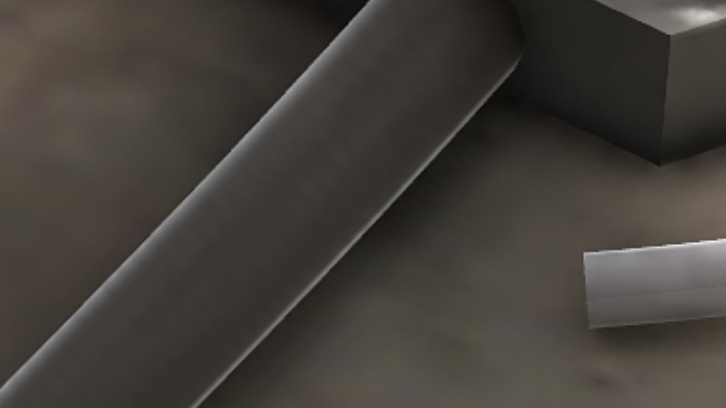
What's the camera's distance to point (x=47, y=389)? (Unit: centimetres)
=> Around 58cm.
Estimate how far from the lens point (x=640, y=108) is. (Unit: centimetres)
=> Around 63cm.
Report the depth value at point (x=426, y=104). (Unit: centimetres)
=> Around 62cm.
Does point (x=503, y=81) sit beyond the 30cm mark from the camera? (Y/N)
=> Y.
